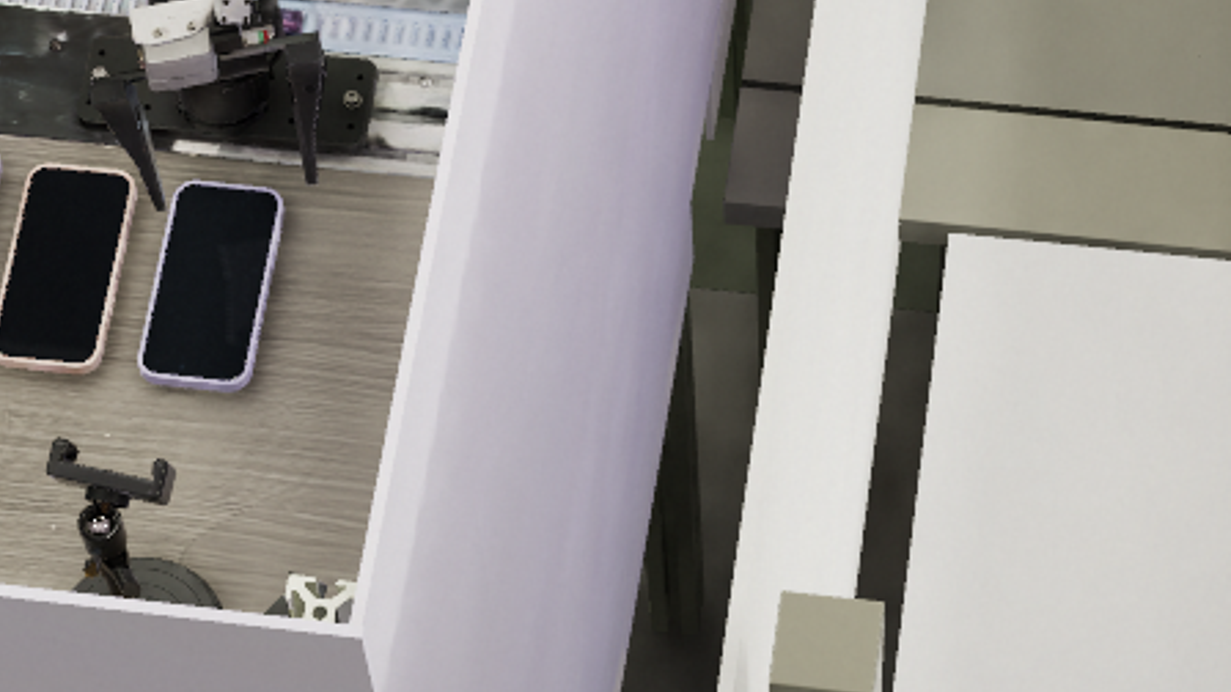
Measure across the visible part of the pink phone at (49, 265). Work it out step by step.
Actual span ≈ 7.7 cm
Edge pixels: (8, 257), (117, 280)
Span in the image = √((117 − 8)² + (280 − 257)²) = 111 px
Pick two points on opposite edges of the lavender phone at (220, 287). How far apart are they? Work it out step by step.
Actual span ≈ 7.6 cm
Edge pixels: (156, 274), (266, 297)
Span in the image = √((266 − 156)² + (297 − 274)²) = 112 px
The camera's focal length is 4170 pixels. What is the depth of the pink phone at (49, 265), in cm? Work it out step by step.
Distance = focal length × actual span ÷ span in the image = 4170 × 7.7 ÷ 111 = 289.3 cm
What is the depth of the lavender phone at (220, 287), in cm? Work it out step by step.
Distance = focal length × actual span ÷ span in the image = 4170 × 7.6 ÷ 112 = 283.0 cm
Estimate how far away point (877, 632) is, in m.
1.591
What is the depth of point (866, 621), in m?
1.593
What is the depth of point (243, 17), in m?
2.377
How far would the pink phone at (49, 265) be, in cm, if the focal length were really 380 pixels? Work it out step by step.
Distance = focal length × actual span ÷ span in the image = 380 × 7.7 ÷ 111 = 26.4 cm
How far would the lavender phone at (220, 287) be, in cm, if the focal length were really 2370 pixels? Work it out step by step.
Distance = focal length × actual span ÷ span in the image = 2370 × 7.6 ÷ 112 = 160.8 cm
